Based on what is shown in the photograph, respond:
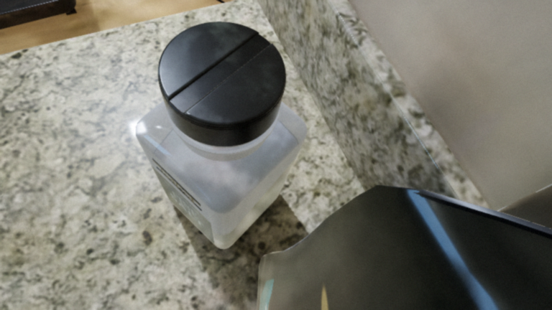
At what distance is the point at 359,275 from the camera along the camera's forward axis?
3.04 inches

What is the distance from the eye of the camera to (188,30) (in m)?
0.148

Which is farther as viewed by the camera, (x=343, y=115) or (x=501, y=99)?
(x=343, y=115)

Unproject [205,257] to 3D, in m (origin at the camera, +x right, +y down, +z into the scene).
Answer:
(-0.057, 0.084, 0.281)

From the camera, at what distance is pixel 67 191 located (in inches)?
11.32

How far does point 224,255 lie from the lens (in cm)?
28.3

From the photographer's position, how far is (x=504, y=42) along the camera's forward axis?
17.3 cm

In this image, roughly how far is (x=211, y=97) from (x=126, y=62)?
0.253m

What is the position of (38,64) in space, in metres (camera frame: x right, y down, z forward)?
(-0.229, -0.088, 0.331)

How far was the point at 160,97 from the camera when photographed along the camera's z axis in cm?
33.4

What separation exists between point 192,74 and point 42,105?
0.252 m

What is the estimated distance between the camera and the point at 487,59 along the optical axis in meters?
0.185

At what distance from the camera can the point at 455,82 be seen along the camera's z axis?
0.209m

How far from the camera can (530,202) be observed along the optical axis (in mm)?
126

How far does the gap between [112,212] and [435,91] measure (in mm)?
263

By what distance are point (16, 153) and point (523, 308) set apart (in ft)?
1.170

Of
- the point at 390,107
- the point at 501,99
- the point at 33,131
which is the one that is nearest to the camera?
the point at 501,99

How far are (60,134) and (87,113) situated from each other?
0.029m

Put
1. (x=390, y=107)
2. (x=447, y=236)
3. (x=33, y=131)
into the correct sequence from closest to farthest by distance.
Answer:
(x=447, y=236) → (x=390, y=107) → (x=33, y=131)

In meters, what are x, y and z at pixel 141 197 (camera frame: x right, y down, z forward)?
(-0.115, 0.036, 0.293)

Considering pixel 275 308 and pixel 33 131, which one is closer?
pixel 275 308

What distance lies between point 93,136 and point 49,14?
33.6cm

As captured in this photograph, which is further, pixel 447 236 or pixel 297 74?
pixel 297 74
